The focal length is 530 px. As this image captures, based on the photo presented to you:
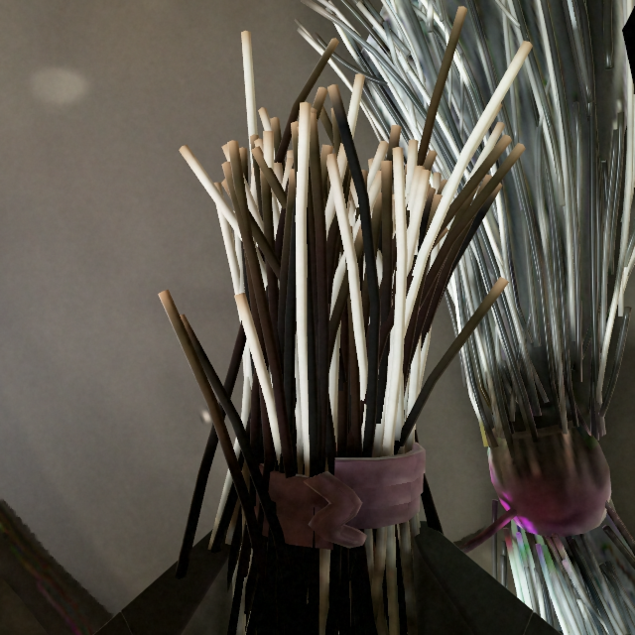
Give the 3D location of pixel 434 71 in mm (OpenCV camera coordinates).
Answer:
(36, -75, 163)

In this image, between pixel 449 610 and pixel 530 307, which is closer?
pixel 449 610

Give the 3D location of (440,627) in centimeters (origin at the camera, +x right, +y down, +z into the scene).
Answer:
(2.0, 5.1, 8.7)

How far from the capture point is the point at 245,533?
0.092 m

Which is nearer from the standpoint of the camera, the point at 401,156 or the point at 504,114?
the point at 401,156

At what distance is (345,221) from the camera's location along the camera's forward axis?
8.9cm

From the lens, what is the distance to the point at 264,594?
8.8 centimetres

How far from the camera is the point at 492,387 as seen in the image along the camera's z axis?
0.522 feet

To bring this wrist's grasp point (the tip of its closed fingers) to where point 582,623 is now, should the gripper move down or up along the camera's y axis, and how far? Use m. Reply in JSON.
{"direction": "down", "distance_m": 0.039}

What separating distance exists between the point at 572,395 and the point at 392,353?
85 mm

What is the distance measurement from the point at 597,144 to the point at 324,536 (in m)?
0.135

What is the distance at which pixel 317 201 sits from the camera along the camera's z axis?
0.087 metres

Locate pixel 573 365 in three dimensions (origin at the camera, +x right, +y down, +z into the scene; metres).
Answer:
(0.075, 0.014, 0.155)

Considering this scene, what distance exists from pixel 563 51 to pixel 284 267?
4.86 inches

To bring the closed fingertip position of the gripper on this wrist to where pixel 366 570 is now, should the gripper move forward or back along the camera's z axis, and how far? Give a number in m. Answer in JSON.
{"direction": "back", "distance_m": 0.022}

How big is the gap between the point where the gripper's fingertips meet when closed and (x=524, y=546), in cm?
8.3

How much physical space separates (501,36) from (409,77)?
1.15 inches

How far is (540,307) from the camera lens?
15.7 centimetres

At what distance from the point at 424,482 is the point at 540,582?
81mm

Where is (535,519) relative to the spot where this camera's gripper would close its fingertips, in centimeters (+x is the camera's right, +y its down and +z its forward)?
(6.2, 0.9, 3.8)

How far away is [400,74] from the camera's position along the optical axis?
0.168 meters

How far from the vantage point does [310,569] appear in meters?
0.087

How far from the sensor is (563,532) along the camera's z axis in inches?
5.85

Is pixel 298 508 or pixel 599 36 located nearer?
pixel 298 508

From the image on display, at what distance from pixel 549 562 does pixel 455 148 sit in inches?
4.93
